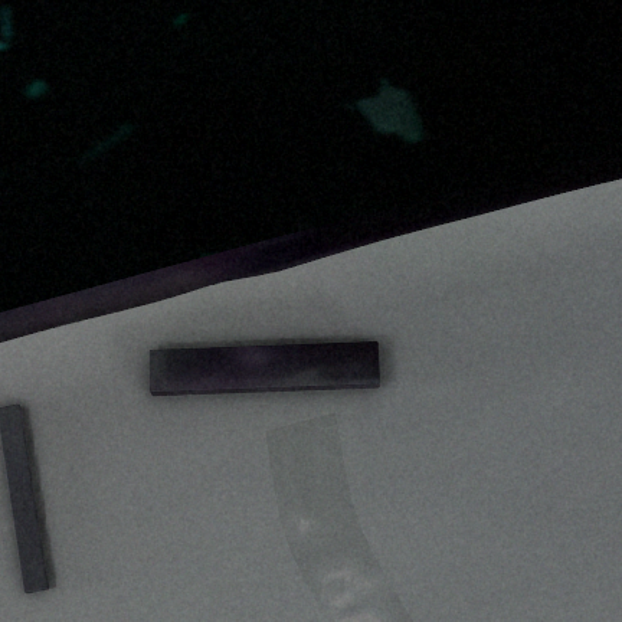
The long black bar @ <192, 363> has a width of 0.06 m.
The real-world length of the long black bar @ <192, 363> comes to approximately 0.28 m.
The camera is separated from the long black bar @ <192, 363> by 1.76 m.
